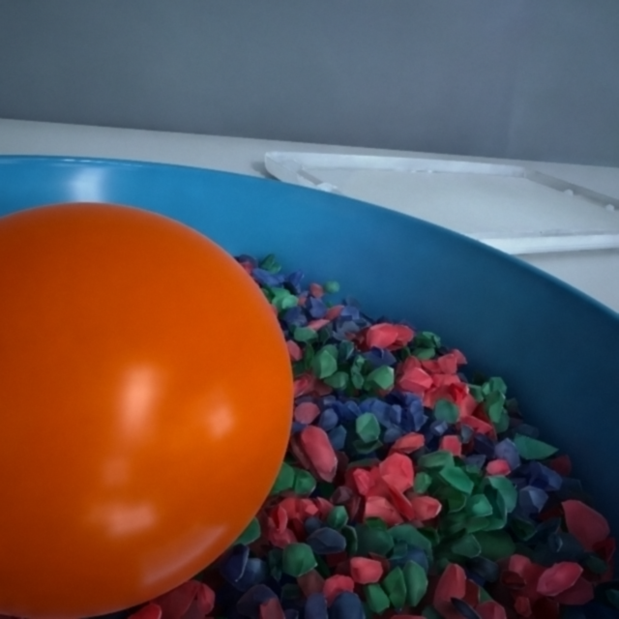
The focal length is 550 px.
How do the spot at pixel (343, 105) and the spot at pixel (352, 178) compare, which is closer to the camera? The spot at pixel (352, 178).
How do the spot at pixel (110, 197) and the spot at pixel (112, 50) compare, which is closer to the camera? The spot at pixel (110, 197).
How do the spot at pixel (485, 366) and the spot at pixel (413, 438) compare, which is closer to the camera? The spot at pixel (413, 438).
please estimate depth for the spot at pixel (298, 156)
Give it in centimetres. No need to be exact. 48 centimetres.
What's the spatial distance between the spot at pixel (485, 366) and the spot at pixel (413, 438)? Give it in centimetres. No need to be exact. Looks like 4 centimetres.
